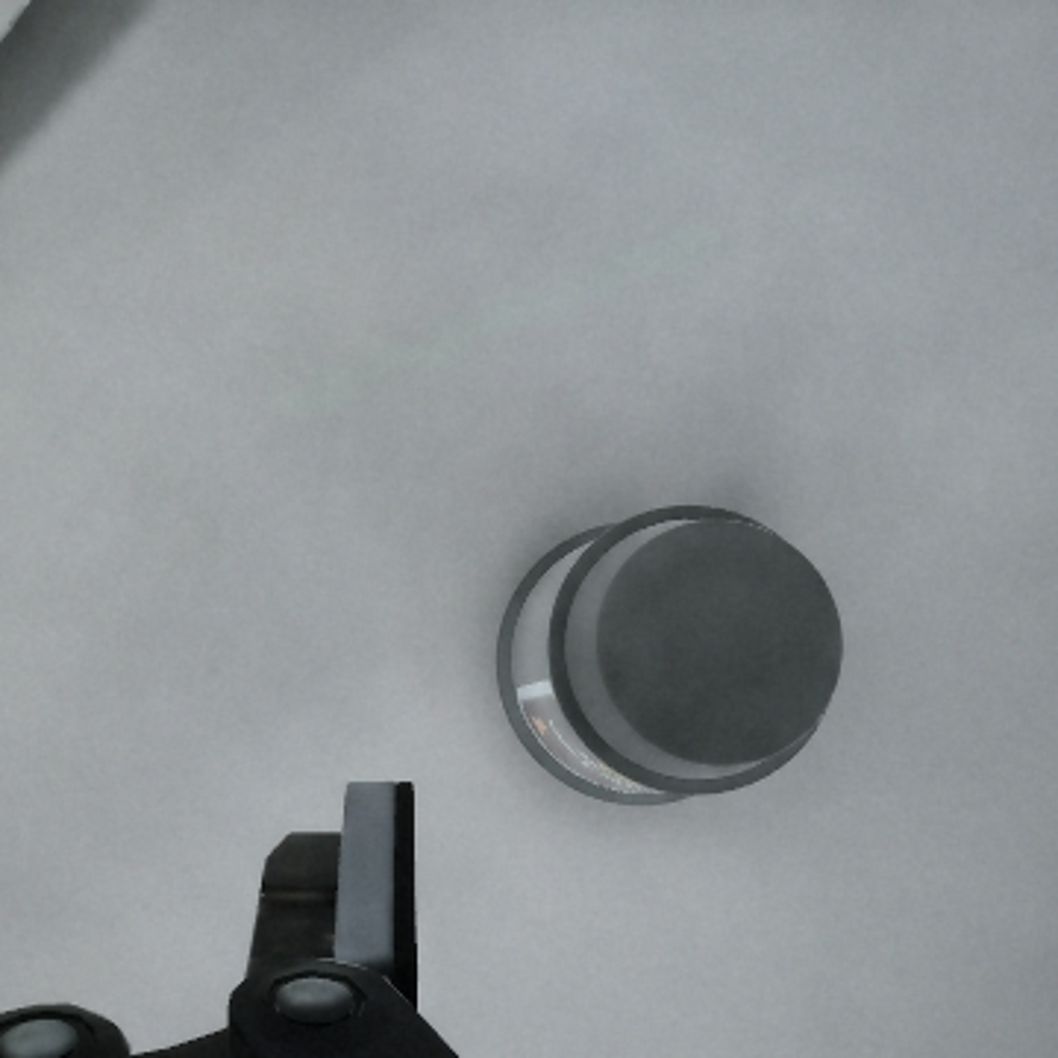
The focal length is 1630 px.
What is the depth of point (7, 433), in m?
0.266
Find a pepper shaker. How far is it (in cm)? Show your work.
Pixel: (686, 695)
Endpoints: (629, 520), (711, 793)
Apparent size = √((711 - 629)² + (793 - 520)²) = 285 px
Real size ≈ 3.6 cm
Depth = focal length × real size / apparent size = 1630 × 3.6 / 285 = 20.6 cm
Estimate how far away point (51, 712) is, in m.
0.261
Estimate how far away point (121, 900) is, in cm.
25.7
